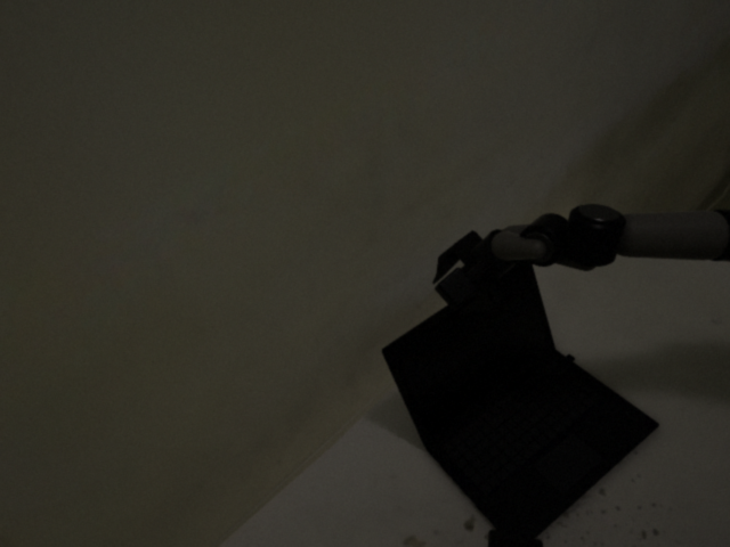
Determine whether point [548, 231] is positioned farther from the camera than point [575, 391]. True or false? False
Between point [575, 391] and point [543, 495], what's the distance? 20cm
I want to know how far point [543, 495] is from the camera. 78cm
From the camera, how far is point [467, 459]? 84cm
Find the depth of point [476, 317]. 86cm
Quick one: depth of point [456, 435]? 88cm
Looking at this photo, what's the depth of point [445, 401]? 87cm
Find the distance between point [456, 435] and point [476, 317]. 21cm
